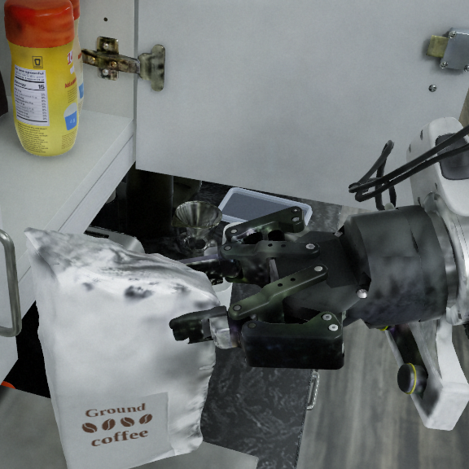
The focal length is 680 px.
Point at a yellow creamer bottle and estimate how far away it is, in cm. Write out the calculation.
Pixel: (41, 94)
Edge pixels: (12, 99), (77, 95)
Size in the image = √((77 − 12)² + (99 − 95)²) = 65 px
Physical size ≈ 7.2 cm
Distance from the camera = focal length × physical size / size in the image = 680 × 7.2 / 65 = 75.3 cm
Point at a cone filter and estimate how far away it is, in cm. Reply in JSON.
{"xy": [195, 213], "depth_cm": 156.4}
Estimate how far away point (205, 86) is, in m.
0.850
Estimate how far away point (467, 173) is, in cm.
42.0
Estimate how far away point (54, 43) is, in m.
0.722
